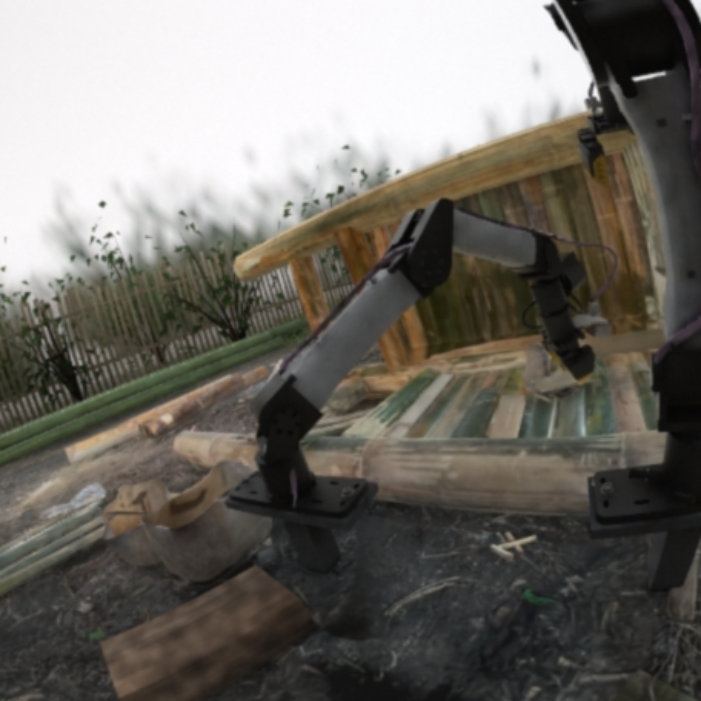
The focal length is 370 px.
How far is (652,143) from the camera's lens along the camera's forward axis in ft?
0.518

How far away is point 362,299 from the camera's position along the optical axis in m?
0.463

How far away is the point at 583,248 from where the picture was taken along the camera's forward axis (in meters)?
0.726

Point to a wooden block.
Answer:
(202, 632)

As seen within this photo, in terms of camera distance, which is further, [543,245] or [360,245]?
[360,245]

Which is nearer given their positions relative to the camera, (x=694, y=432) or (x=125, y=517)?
(x=694, y=432)

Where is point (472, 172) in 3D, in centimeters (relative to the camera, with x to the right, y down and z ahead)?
(28.1, -40.1, 75.4)

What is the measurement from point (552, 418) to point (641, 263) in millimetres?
445

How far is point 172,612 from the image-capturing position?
34.9 cm

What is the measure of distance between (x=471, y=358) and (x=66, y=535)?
3.705 feet

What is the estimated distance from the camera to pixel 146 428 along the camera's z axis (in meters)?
1.428

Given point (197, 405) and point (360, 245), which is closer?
point (360, 245)

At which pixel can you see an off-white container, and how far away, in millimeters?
(208, 537), 514 millimeters

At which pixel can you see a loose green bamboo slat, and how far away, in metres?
(23,546), 0.544 metres

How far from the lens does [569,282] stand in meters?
0.587

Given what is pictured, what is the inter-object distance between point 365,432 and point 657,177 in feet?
2.058

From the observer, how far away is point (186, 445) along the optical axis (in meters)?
0.954

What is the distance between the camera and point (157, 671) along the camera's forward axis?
0.826 feet

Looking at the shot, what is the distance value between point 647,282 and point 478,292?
1.428 feet

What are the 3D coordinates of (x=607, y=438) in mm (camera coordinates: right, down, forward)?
(337, 115, 399)
